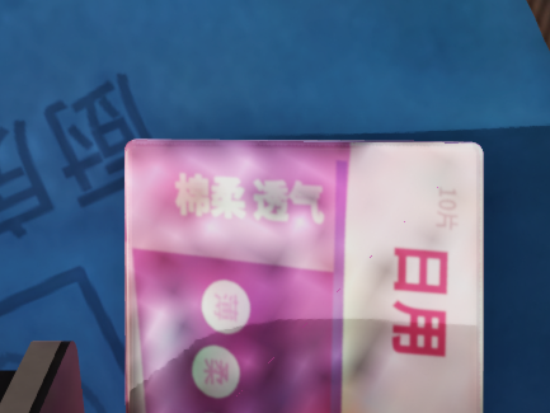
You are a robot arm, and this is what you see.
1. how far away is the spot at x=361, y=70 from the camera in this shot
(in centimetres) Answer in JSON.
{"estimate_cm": 22.7}
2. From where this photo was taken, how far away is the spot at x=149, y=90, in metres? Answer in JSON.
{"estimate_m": 0.230}
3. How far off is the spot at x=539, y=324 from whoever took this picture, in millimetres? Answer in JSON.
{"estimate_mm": 229}
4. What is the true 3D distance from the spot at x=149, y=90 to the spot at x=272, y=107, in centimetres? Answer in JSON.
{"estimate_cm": 2.7}
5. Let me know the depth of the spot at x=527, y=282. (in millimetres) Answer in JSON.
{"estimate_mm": 228}
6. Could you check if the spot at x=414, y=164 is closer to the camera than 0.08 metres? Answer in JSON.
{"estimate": false}
